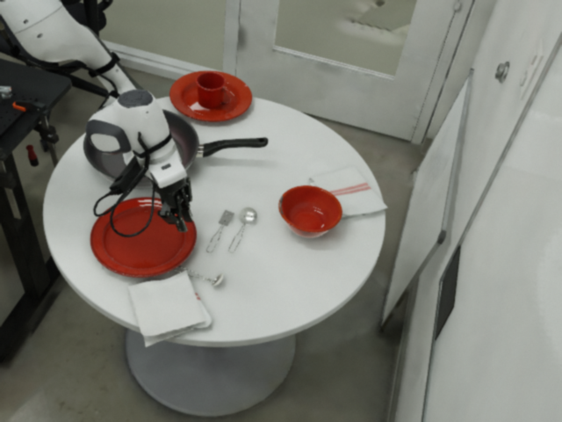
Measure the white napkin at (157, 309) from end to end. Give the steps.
Physical size: about 15.2 cm
Endpoints: (134, 317), (198, 296)
Size in the image = sqrt((198 - 134)^2 + (317 - 296)^2) = 67 px
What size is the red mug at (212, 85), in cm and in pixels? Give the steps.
Physical size: about 11.5 cm
Endpoints: (211, 72), (215, 109)
Size in the image = sqrt((215 - 211)^2 + (109 - 72)^2) = 37 px
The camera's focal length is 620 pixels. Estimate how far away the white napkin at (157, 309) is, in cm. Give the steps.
Depth = focal length * physical size / size in the image = 620 * 15.2 / 67 = 140.7 cm
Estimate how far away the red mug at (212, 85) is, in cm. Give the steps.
Depth = focal length * physical size / size in the image = 620 * 11.5 / 37 = 192.7 cm
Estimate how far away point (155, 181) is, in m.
1.302
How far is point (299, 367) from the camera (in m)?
2.181
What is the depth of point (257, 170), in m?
1.777
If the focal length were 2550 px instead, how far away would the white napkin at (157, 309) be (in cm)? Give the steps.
Depth = focal length * physical size / size in the image = 2550 * 15.2 / 67 = 578.5 cm
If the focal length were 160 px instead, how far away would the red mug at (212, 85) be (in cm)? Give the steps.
Depth = focal length * physical size / size in the image = 160 * 11.5 / 37 = 49.7 cm
